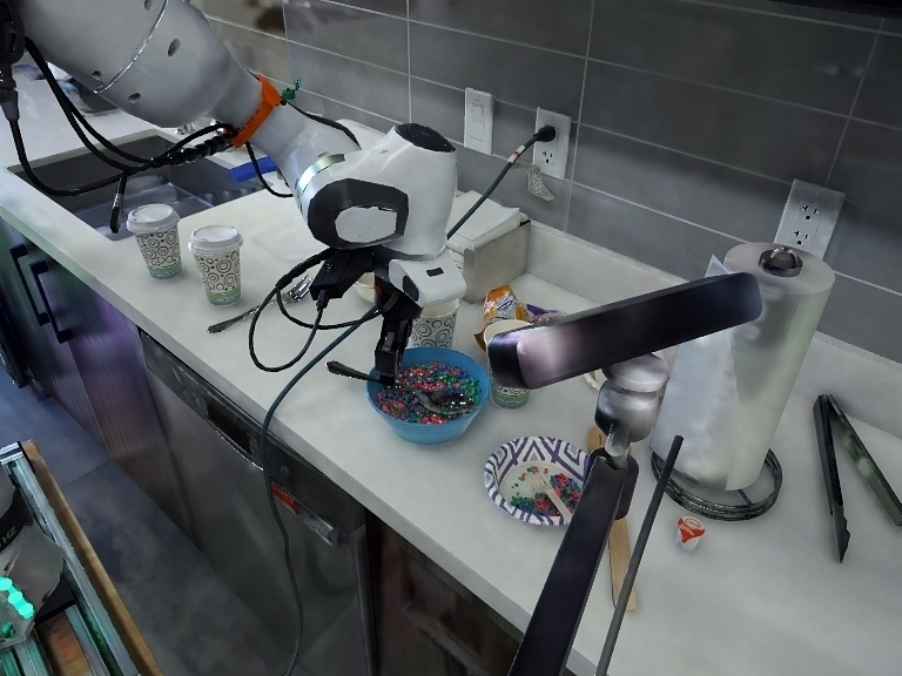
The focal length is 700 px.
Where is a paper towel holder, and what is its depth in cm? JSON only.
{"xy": [778, 477], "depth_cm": 92.9}
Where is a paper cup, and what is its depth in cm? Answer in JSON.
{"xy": [220, 272], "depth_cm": 121.7}
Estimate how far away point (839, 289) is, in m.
1.001
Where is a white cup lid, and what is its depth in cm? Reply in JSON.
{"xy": [204, 243], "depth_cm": 118.4}
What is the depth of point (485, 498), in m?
0.915
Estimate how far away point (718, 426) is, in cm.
84.4
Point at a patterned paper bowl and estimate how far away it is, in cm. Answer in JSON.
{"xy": [509, 472], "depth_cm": 94.3}
